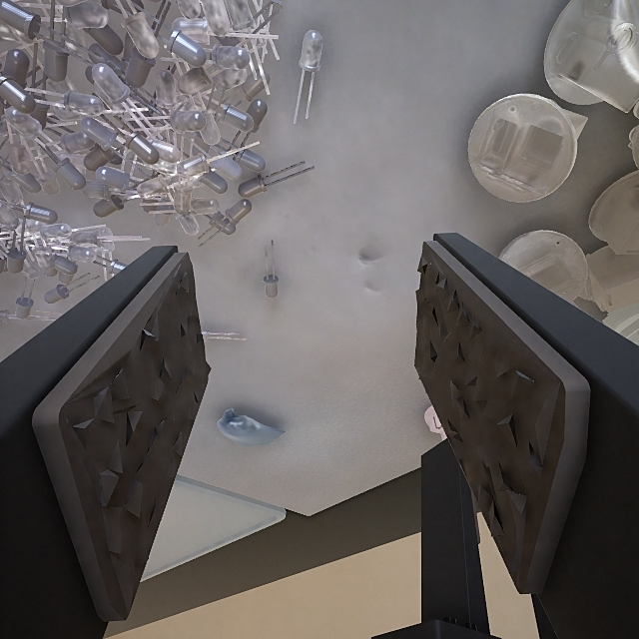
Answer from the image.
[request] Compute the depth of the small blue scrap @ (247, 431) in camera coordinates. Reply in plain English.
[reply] Looks like 24.3 cm.
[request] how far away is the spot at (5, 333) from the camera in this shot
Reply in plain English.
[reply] The depth is 19.5 cm.
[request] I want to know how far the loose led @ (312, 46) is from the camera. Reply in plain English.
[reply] That's 11.4 cm.
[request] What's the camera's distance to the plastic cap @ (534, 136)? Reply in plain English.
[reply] Close to 13.7 cm.
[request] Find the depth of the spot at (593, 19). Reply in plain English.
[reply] 11.1 cm or so.
